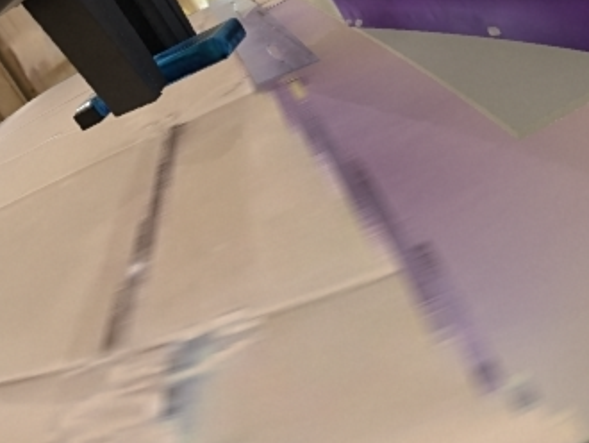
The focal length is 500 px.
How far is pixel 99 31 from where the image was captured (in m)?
0.146

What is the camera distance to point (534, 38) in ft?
0.421

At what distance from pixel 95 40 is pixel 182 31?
44 mm

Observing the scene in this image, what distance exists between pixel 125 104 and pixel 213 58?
0.122 feet

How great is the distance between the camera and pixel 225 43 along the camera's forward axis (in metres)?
0.160

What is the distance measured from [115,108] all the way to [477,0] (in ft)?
0.431

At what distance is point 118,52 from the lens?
0.152 meters

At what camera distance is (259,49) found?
24.3cm

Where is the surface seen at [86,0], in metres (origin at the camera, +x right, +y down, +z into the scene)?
(-0.064, -0.073, 0.140)

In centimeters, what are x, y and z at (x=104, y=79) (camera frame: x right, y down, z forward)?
(-6.6, -5.1, 16.2)

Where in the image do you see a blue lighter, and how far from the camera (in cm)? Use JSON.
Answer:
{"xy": [200, 58], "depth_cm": 16.3}

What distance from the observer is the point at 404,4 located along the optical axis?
0.547ft

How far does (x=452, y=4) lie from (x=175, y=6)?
106mm

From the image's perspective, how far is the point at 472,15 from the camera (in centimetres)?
14.3

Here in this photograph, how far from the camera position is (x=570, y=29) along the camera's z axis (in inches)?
4.51
